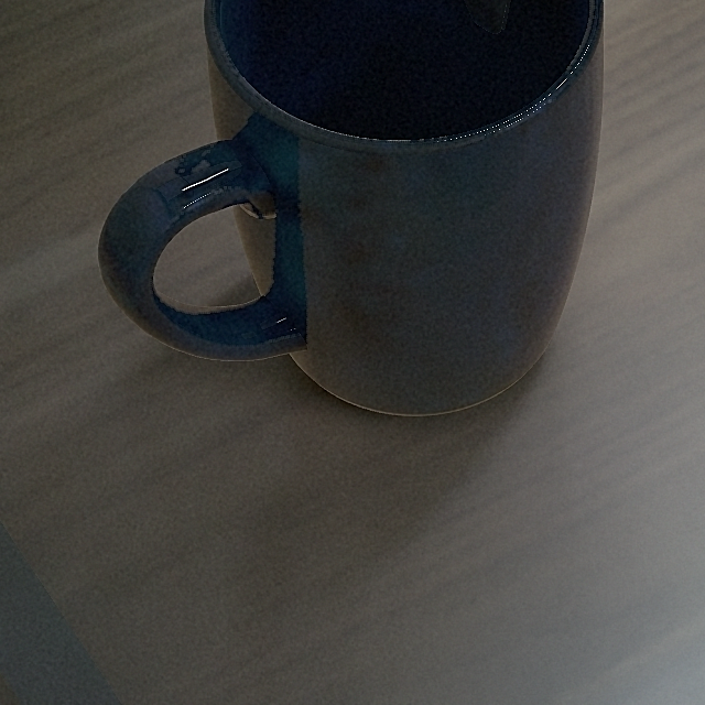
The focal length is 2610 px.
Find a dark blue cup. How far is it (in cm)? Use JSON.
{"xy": [414, 194], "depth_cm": 53.4}
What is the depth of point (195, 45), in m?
0.686
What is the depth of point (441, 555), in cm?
59.1
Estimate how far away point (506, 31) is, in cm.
60.3
